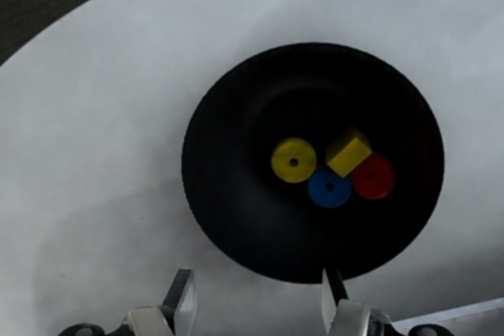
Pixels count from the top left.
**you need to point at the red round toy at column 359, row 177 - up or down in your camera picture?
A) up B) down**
A

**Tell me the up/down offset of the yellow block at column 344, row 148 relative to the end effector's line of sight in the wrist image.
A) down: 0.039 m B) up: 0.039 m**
B

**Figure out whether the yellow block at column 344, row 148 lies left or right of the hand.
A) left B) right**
B

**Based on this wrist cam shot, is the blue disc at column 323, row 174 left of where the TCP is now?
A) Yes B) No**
B

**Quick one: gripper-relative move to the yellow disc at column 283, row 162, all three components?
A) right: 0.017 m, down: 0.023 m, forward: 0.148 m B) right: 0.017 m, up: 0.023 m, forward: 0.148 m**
B

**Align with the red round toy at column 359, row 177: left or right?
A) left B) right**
B

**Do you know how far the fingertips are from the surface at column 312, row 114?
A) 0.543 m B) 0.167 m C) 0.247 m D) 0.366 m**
B

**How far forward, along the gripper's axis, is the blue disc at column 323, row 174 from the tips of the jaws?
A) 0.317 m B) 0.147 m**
B

